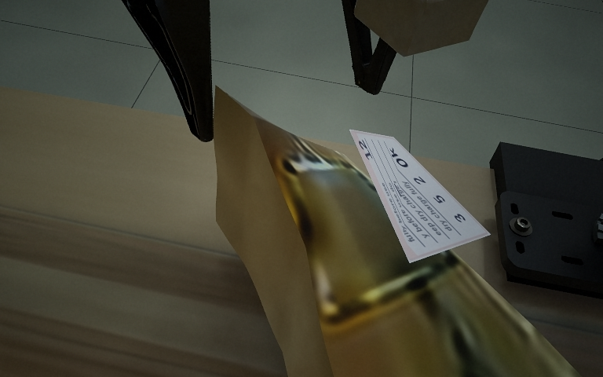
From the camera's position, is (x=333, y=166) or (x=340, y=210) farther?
(x=333, y=166)

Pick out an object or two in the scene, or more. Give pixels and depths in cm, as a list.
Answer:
- long gold parcel (304, 201): 24.3 cm

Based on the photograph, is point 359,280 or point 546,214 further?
point 546,214

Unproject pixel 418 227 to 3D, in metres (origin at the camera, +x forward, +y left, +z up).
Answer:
(0.248, -0.053, -0.018)

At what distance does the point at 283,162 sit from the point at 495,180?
0.261 meters

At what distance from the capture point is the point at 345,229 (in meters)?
0.250

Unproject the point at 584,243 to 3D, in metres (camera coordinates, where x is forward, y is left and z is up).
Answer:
(0.379, -0.196, -0.038)

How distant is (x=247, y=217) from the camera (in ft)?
0.986

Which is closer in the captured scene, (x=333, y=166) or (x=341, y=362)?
(x=341, y=362)

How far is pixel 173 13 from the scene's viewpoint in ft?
0.629

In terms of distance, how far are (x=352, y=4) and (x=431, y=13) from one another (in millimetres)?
132

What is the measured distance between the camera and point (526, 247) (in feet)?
1.217

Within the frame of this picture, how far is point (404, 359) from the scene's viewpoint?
0.219m

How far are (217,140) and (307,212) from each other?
0.080 m

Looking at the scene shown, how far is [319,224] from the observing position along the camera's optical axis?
0.791 ft

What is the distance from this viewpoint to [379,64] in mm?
273

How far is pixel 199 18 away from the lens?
0.651 ft

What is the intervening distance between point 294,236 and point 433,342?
74mm
